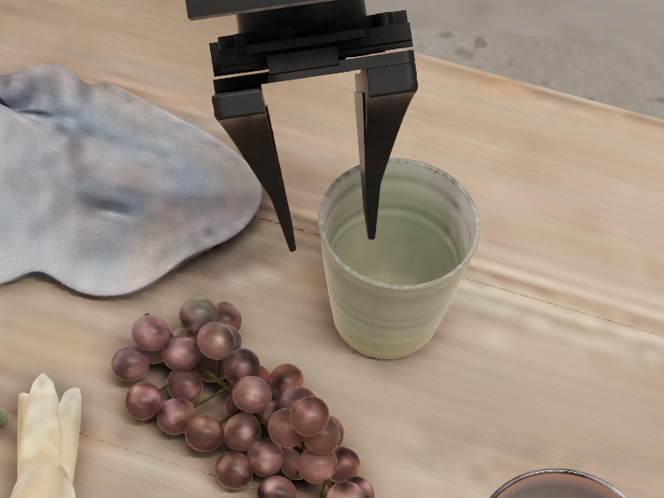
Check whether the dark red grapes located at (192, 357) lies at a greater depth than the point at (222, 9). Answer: Yes
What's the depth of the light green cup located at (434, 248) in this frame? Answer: About 817mm
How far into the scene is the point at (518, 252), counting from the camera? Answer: About 861mm
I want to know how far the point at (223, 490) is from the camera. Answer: About 770mm
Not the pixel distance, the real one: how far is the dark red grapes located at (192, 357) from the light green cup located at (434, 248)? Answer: About 135mm
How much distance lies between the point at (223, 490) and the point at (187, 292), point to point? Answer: About 114mm
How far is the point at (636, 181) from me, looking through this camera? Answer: About 893mm
